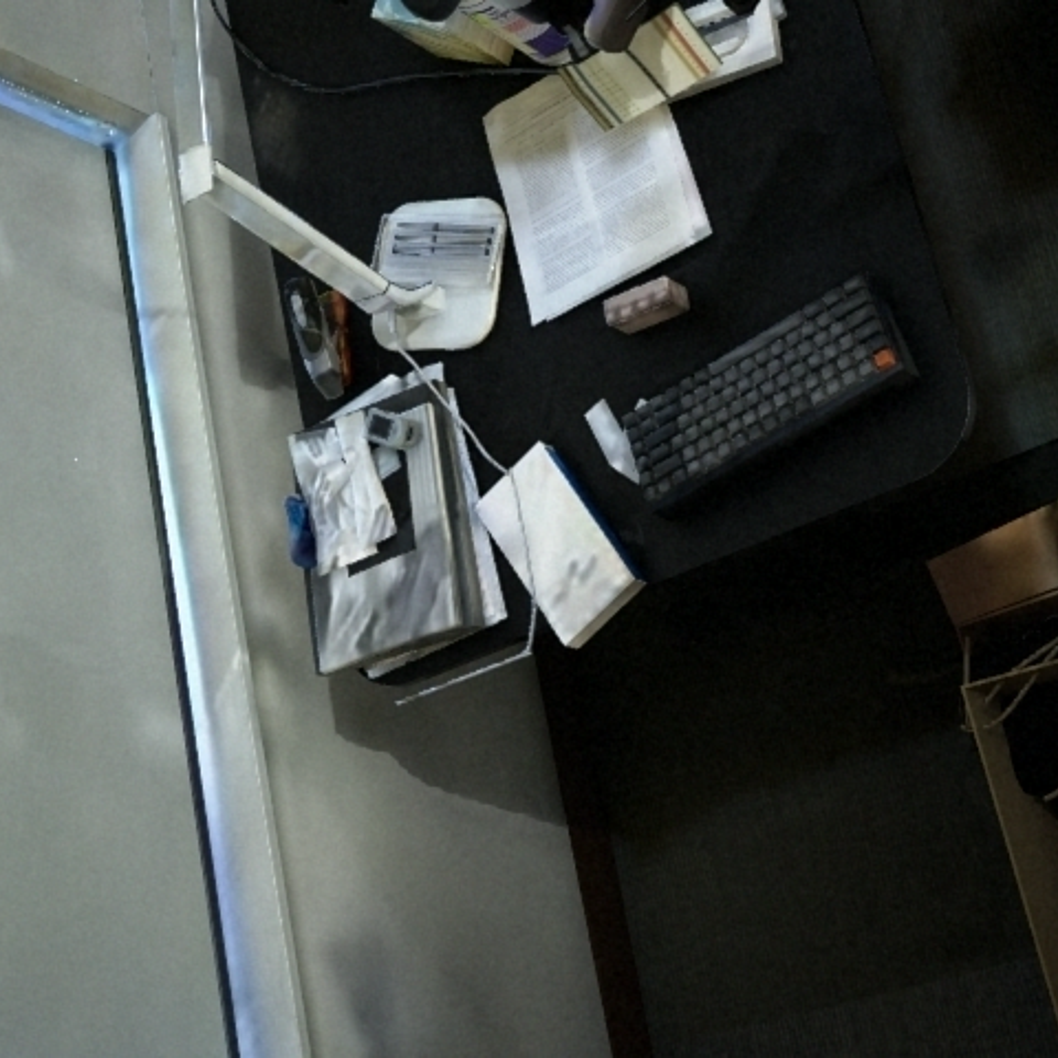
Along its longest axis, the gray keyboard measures 0.31 m.
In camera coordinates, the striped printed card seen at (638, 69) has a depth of 2.22 m.
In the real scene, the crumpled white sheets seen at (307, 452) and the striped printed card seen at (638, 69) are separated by 0.59 m, point to point.
